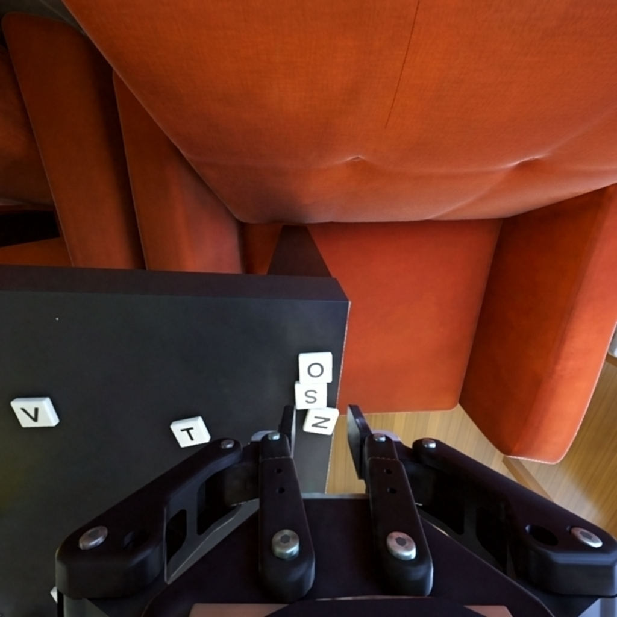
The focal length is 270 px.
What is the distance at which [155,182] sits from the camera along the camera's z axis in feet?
1.043

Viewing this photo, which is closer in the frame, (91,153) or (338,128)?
(338,128)

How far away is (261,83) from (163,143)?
17.5cm

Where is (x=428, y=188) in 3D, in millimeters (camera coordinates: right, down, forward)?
(157, -156, 357)

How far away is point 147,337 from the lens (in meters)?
0.151

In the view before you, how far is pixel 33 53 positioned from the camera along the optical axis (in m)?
0.290

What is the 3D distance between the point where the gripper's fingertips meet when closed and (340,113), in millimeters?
230

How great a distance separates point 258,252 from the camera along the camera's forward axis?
58.1 cm

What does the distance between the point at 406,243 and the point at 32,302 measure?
22.79 inches

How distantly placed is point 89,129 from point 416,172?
384 mm

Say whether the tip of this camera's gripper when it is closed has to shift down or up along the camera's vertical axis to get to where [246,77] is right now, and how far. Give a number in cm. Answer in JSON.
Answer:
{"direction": "up", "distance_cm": 22.5}

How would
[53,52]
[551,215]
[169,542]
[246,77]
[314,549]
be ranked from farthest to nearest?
[551,215], [53,52], [246,77], [169,542], [314,549]

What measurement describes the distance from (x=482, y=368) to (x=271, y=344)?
27.15 inches

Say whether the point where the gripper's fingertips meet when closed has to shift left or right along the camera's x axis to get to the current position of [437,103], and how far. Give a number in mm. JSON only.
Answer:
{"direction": "right", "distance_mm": 90}

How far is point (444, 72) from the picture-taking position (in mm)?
183

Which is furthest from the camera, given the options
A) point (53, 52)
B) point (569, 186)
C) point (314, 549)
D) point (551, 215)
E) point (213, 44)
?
point (551, 215)

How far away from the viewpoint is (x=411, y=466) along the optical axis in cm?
10.6

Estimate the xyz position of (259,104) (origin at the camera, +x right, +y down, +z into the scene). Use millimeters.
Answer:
(-38, -156, 209)

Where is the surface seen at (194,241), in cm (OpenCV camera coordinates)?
(-15.1, -8.9, 36.1)

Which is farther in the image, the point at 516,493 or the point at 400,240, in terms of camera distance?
the point at 400,240

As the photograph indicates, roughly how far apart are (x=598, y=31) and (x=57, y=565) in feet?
1.098

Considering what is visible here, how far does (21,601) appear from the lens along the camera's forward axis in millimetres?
240

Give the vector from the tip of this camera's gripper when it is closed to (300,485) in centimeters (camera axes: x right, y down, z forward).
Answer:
(-1.3, 6.5, 4.3)

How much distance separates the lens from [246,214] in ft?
1.623

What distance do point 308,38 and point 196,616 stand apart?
0.800 feet

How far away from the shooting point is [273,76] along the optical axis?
18.5 cm

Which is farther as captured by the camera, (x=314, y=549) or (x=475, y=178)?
(x=475, y=178)
